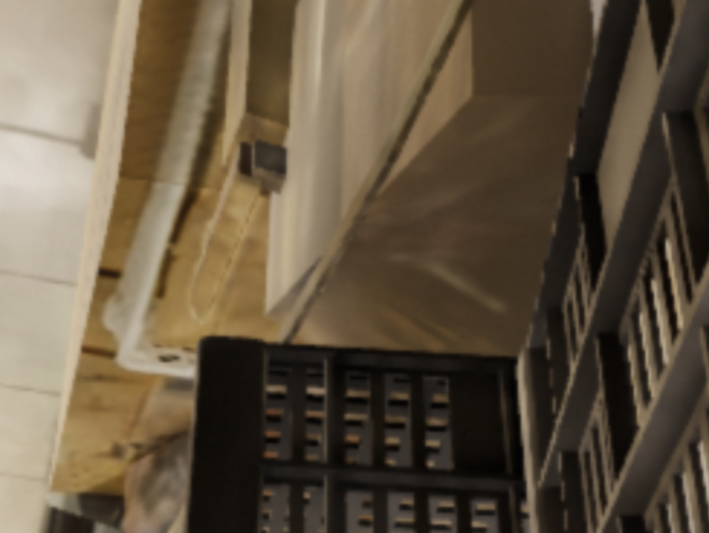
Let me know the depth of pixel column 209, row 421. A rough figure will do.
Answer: 40 cm
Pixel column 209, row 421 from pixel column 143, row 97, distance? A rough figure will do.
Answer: 39 cm
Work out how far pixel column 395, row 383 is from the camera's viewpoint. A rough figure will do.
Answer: 44 cm
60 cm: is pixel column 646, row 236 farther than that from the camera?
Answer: no
